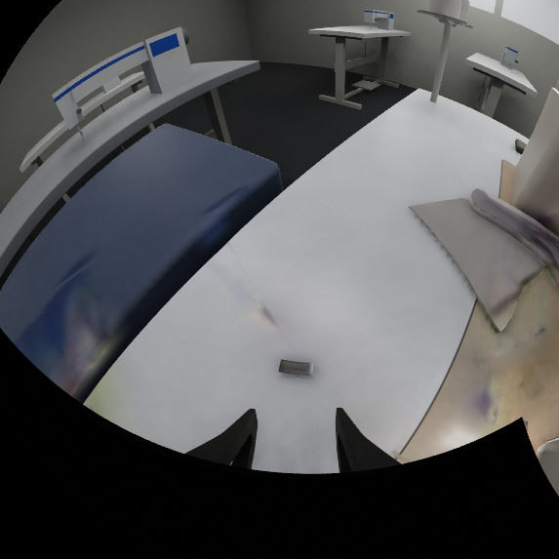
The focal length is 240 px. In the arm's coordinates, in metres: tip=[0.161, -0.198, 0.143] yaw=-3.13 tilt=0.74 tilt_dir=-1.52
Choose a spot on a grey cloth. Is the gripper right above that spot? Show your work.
Grey cloth: pixel (485, 252)
Spot straight below the gripper: (301, 410)
Gap right in the picture ≈ 0.193 m
Gap up in the picture ≈ 0.131 m
Picture right, in the arm's axes = (cos(yaw), sin(yaw)) = (cos(-3.13), sin(-3.13)) = (-1.000, -0.012)
Picture up, in the arm's axes = (-sin(yaw), cos(yaw)) = (0.012, -1.000)
Move = gap right × picture right + gap up × picture up = 0.193 × (-1.000, -0.012) + 0.131 × (0.012, -1.000) = (-0.191, -0.133) m
Target = tip + move = (0.161, -0.198) + (-0.191, -0.133) = (-0.030, -0.331) m
Length of the move = √((-0.191)² + (-0.133)²) = 0.233 m
Lined up (within 0.02 m)? 0.233 ≥ 0.02, so no
